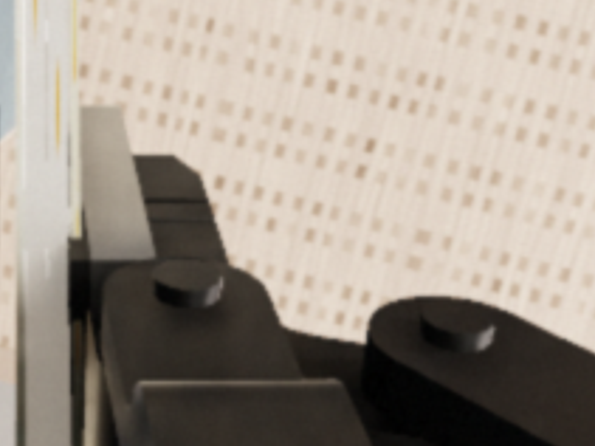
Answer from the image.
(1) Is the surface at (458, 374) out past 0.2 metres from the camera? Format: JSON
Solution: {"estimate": false}
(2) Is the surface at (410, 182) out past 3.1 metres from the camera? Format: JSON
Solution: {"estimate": false}
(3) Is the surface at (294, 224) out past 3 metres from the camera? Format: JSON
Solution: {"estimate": false}
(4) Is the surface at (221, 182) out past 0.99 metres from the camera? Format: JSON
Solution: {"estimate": true}
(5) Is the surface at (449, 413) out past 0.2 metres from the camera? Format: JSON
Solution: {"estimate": false}
